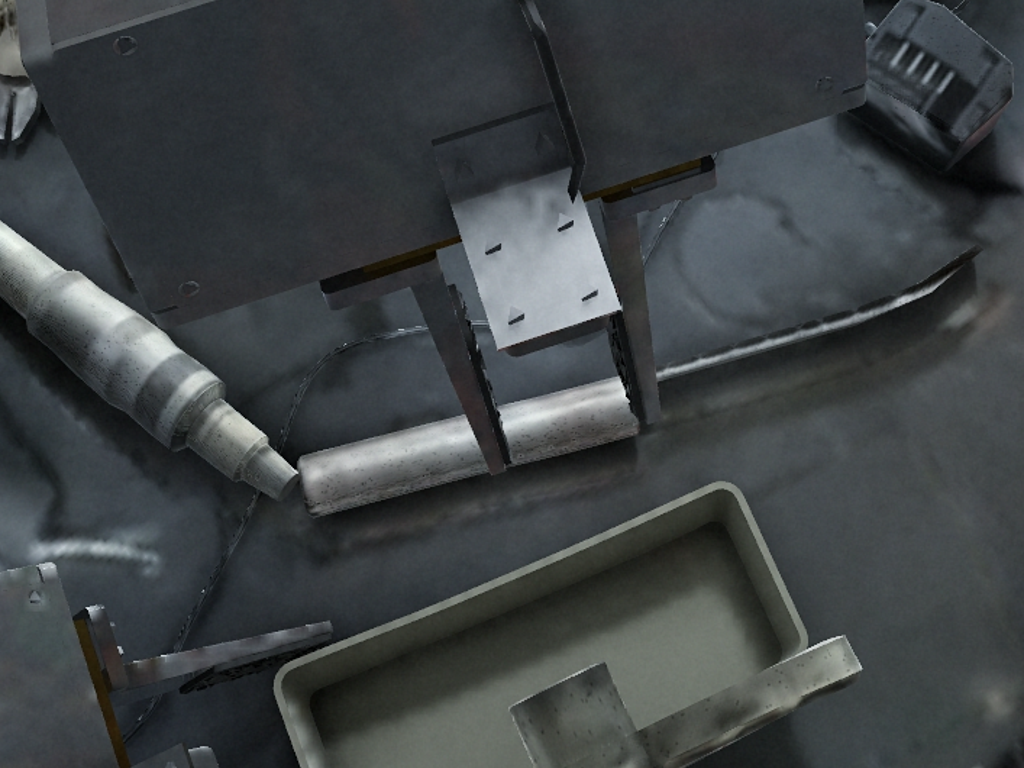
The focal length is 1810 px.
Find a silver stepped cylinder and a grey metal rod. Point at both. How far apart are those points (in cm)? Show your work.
Silver stepped cylinder: pixel (129, 365), depth ≈ 65.1 cm
Grey metal rod: pixel (339, 476), depth ≈ 64.2 cm
Difference in the image plane ≈ 8.5 cm
Depth difference = 65.1 - 64.2 = 0.9 cm
Distance = √(difference in the image plane² + depth difference²) = √(8.5² + 0.9²) = 8.5 cm
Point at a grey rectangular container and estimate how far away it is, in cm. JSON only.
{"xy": [509, 694], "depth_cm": 63.3}
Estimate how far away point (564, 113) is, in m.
0.368
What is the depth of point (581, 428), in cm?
64.5
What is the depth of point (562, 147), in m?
0.384
